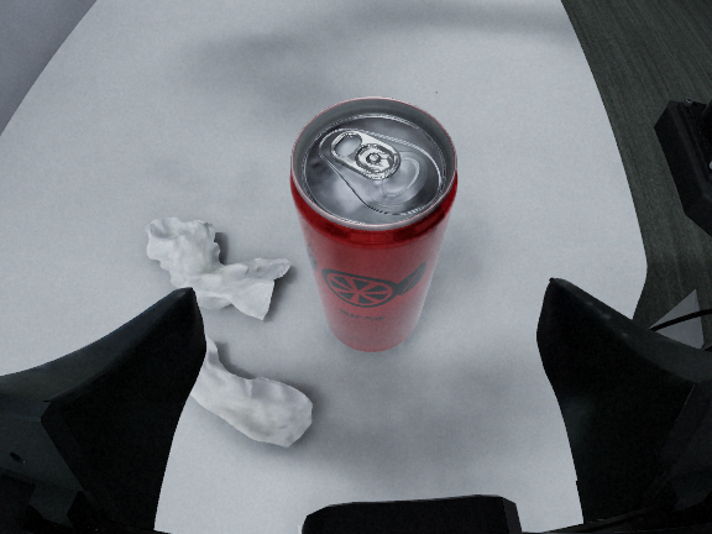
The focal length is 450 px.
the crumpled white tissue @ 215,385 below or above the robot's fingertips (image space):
Below.
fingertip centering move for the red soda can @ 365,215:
2 mm to the left; 22 mm up.
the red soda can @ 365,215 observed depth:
136 mm.
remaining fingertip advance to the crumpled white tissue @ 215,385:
61 mm.
